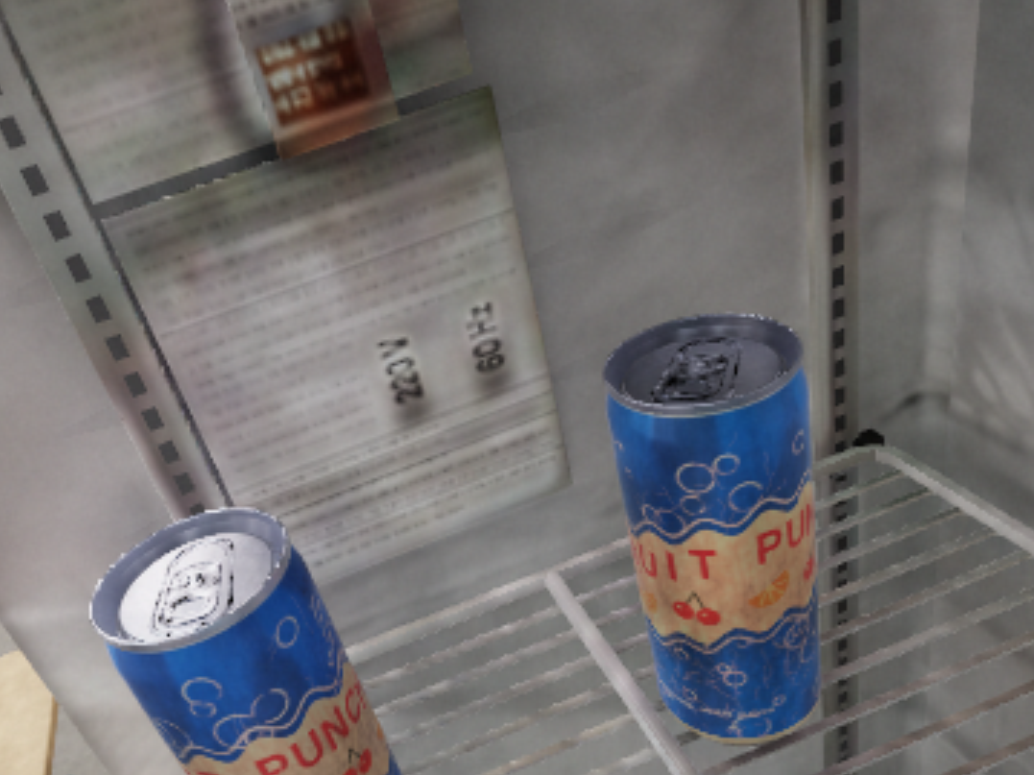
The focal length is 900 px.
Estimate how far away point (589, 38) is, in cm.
29.6
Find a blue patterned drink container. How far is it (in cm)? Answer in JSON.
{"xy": [698, 468], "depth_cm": 23.0}
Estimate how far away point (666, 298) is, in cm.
35.1
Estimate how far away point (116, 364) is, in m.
0.303
